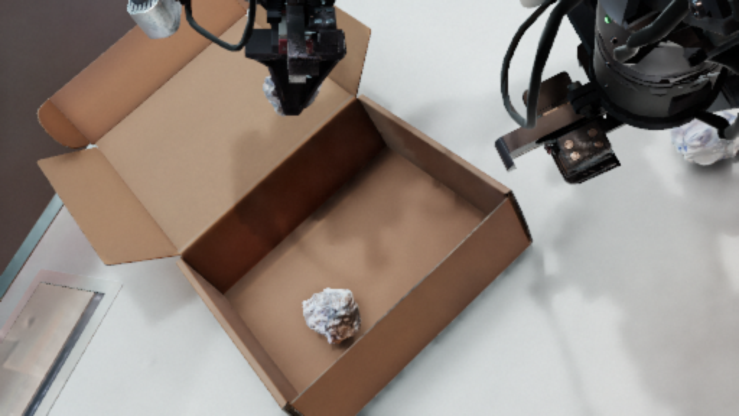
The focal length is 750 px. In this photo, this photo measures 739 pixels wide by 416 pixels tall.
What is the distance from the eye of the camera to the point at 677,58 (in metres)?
0.29

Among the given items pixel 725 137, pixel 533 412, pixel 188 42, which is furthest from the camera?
pixel 188 42

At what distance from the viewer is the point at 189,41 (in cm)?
72.4

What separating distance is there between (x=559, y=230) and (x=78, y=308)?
45.0cm

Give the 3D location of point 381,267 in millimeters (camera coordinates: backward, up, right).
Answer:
(-579, -46, 9)

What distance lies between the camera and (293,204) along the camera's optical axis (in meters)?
0.63

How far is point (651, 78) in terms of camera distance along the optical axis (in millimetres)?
315

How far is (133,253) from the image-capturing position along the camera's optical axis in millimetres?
588

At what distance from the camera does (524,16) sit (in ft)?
2.26

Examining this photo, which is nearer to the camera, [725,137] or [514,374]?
[725,137]

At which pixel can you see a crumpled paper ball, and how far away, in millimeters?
(332, 317), 536 millimeters

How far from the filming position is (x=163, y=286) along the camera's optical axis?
676 mm

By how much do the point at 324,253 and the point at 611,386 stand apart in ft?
0.83

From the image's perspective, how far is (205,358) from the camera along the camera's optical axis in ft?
1.98

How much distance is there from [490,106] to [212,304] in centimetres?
28.4

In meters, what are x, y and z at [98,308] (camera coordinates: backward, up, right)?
(-0.693, -0.093, -0.251)

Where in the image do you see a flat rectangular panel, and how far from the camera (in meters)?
[19, 364], 0.693 meters

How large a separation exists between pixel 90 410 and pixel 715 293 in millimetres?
488
